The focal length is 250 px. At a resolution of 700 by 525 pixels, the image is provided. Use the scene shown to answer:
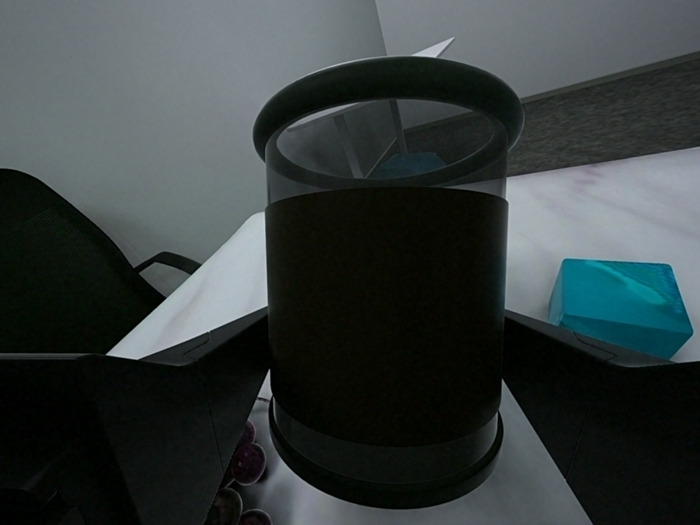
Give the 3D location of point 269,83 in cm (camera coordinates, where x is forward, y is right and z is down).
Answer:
(134.1, -43.6, -96.5)

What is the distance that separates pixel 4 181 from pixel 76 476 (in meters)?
1.035

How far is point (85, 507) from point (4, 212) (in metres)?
1.021

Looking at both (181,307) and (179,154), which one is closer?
(181,307)

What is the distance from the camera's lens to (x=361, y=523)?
4.51 inches

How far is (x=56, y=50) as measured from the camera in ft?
2.365

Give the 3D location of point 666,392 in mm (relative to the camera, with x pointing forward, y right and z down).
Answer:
(45, 58, 24)

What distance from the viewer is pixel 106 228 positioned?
0.824 meters

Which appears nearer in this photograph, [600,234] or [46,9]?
[600,234]

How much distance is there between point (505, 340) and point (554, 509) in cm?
7.6

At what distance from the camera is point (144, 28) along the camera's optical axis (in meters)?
0.887

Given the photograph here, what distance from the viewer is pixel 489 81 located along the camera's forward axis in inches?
2.13

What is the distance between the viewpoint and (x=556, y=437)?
0.223 feet

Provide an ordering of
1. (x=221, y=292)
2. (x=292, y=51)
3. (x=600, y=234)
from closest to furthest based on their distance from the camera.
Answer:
(x=600, y=234) < (x=221, y=292) < (x=292, y=51)

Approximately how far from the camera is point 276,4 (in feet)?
4.466

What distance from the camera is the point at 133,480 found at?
44 mm
